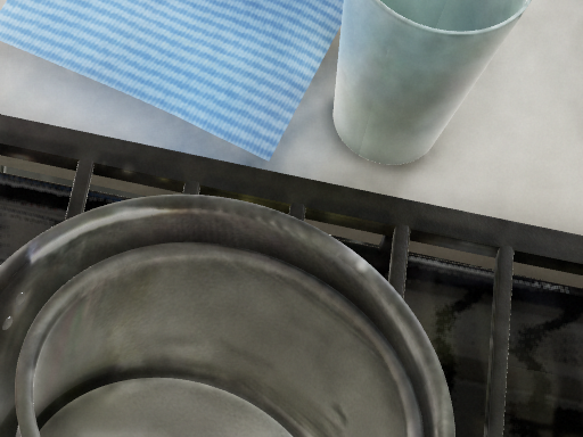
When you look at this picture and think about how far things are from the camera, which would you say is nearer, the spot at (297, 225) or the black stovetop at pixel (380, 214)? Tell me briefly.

the spot at (297, 225)

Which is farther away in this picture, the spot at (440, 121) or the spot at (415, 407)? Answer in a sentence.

It would be the spot at (440, 121).

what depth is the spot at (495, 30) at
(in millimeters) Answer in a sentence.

It's roughly 788 millimetres from the lens.

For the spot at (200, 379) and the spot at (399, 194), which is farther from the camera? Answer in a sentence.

I'd go with the spot at (399, 194).

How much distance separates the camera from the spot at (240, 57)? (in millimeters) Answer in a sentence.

It's 872 millimetres away.

